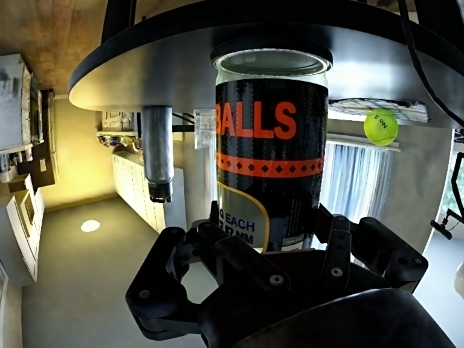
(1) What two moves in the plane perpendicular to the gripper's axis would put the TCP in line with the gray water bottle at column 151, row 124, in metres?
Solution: 0.222 left / 0.067 up
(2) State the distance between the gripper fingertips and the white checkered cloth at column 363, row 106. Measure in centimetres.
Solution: 29.1
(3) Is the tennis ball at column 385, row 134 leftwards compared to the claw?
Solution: No
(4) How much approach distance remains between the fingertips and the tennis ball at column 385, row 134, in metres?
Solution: 0.114
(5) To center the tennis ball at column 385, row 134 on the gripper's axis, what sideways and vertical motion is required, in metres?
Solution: 0.232 right / 0.066 up
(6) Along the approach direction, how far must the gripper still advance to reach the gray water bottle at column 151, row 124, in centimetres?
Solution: 35.9
